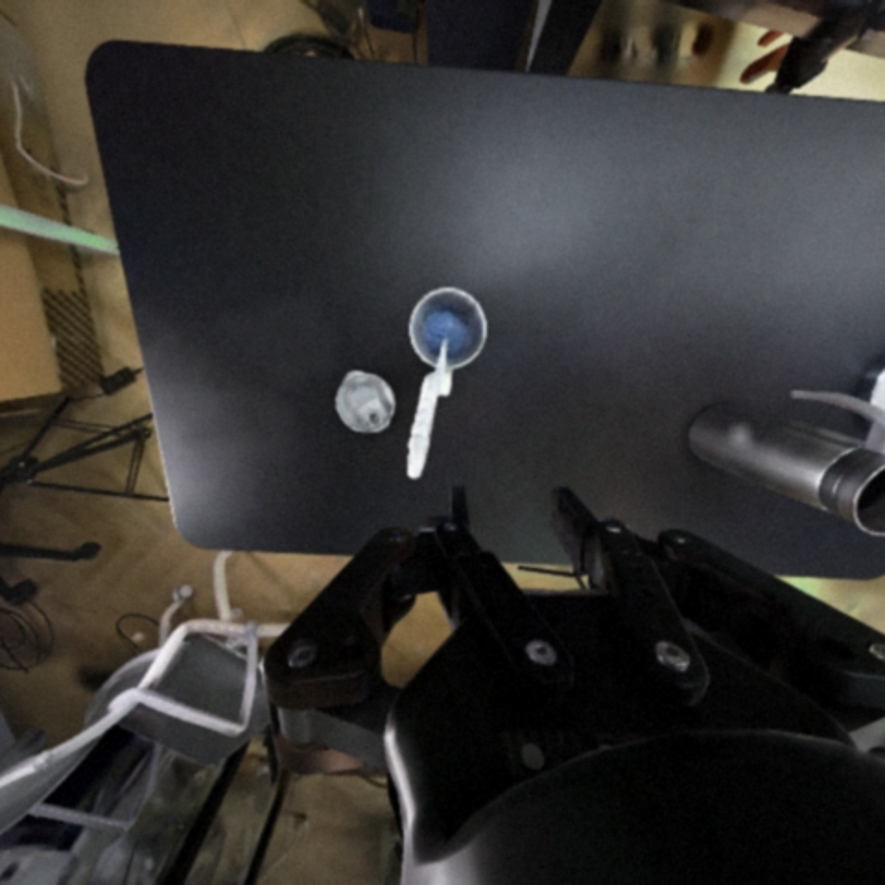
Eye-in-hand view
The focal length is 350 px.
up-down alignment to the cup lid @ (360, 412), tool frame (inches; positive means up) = -1
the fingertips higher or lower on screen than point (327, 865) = higher
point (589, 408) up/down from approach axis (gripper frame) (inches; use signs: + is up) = -1
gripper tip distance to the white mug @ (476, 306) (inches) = 11
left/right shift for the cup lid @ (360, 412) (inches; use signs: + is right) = -6
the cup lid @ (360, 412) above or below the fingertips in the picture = above
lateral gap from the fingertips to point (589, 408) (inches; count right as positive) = +8
